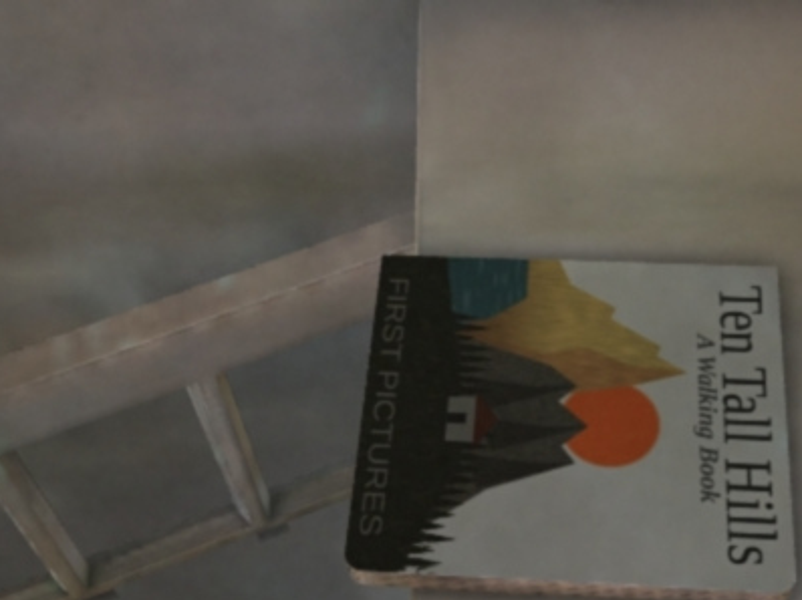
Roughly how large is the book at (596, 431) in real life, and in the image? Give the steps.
Physical span ≈ 18.0 cm
Edge pixels: (360, 424), (787, 437)
Span in pixels = √((787 - 360)² + (437 - 424)²) = 427 px
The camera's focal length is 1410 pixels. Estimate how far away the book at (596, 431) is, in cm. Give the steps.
Depth = focal length · physical span / span in pixels = 1410 · 18.0 / 427 = 59.4 cm
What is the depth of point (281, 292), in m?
0.800
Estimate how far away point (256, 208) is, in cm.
93.8
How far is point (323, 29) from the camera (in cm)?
80.1
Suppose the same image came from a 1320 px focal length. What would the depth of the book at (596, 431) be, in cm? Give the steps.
Depth = focal length · physical span / span in pixels = 1320 · 18.0 / 427 = 55.6 cm
